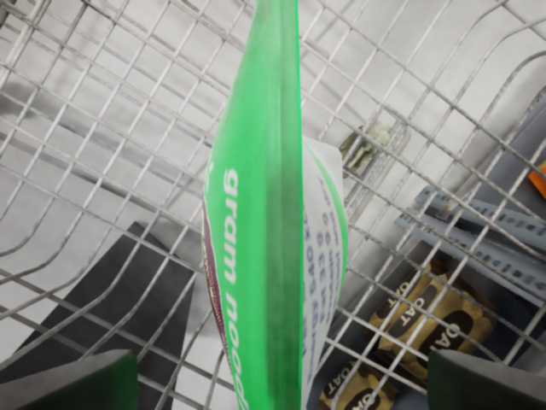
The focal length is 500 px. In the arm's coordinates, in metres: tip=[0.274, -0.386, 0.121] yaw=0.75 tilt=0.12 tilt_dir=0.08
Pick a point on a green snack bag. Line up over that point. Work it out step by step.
Green snack bag: pixel (286, 266)
Spot straight below the gripper: (265, 306)
Offset right in the image ≈ 0.004 m
Offset up in the image ≈ 0.016 m
Image right, in the arm's axes = (cos(yaw), sin(yaw)) = (cos(0.75), sin(0.75)) = (0.732, 0.682)
Image up, in the arm's axes = (-sin(yaw), cos(yaw)) = (-0.682, 0.732)
Move = offset right × image right + offset up × image up = 0.004 × (0.732, 0.682) + 0.016 × (-0.682, 0.732) = (-0.008, 0.014) m
Goal = tip + move = (0.274, -0.386) + (-0.008, 0.014) = (0.266, -0.372) m
Length of the move = √((-0.008)² + 0.014²) = 0.016 m
Lined up to begin with (within 0.02 m)? 0.016 < 0.02, so yes
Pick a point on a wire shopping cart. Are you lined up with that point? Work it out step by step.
Wire shopping cart: pixel (4, 76)
Spot straight below the gripper: (265, 306)
Offset right in the image ≈ -0.173 m
Offset up in the image ≈ 0.082 m
Image right, in the arm's axes = (cos(yaw), sin(yaw)) = (cos(0.75), sin(0.75)) = (0.732, 0.682)
Image up, in the arm's axes = (-sin(yaw), cos(yaw)) = (-0.682, 0.732)
Move = offset right × image right + offset up × image up = -0.173 × (0.732, 0.682) + 0.082 × (-0.682, 0.732) = (-0.183, -0.058) m
Goal = tip + move = (0.274, -0.386) + (-0.183, -0.058) = (0.091, -0.444) m
Length of the move = √((-0.183)² + (-0.058)²) = 0.192 m
Lined up (within 0.02 m)? 0.192 ≥ 0.02, so no
